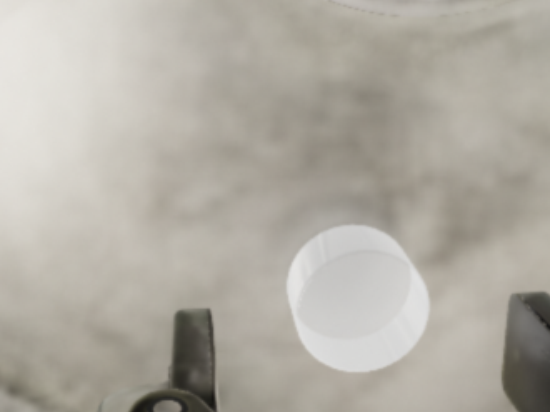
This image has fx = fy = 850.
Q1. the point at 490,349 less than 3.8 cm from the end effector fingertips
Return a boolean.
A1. False

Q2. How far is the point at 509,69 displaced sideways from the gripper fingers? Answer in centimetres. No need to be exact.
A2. right by 4

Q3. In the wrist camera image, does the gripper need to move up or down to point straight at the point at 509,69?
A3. up

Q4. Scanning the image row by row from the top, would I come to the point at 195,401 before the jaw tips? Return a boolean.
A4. False

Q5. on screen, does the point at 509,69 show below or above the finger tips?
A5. Above

